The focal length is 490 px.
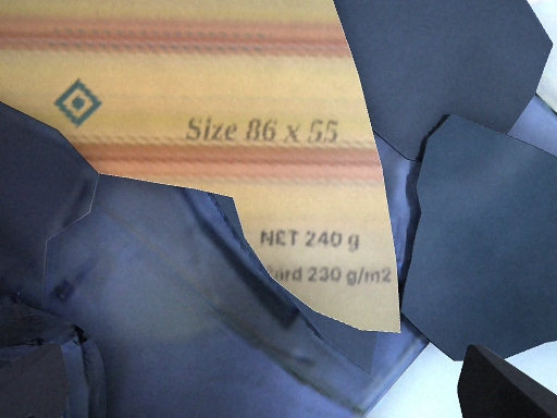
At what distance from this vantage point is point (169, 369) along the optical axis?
20.5 centimetres

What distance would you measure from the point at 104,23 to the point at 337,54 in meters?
0.095

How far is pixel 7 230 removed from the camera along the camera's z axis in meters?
0.195

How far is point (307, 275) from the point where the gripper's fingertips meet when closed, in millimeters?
91

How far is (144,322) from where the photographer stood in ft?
0.673

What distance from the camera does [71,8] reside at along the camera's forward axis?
0.647 feet

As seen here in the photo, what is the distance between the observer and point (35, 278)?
196 millimetres

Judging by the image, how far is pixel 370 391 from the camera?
0.682 ft

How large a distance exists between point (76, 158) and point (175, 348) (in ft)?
0.287

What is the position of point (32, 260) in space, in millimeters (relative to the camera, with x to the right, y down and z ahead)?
(-98, 21, 195)

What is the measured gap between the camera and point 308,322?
20.7 cm

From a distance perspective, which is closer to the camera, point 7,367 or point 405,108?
point 7,367

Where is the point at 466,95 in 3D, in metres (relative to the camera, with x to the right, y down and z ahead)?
(0.079, -0.048, 0.205)

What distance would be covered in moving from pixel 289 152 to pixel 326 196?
0.023m

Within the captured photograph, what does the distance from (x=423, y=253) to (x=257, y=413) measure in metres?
0.097

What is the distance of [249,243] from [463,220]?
8.7cm

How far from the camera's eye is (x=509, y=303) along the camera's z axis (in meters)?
0.208

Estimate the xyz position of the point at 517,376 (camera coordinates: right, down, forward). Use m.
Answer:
(0.044, 0.031, 0.090)

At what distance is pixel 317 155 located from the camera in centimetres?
20.0

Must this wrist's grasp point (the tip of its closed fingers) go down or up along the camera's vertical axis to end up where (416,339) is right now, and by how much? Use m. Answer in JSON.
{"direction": "down", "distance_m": 0.020}

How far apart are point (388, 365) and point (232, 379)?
0.218 ft

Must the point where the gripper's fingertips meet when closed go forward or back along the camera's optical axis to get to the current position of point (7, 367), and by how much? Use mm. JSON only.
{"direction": "back", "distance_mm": 17}

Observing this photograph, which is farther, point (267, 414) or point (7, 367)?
point (267, 414)

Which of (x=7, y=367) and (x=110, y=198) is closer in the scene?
(x=7, y=367)

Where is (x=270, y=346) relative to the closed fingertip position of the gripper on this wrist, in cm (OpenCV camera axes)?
(0.0, 2.3, 9.6)
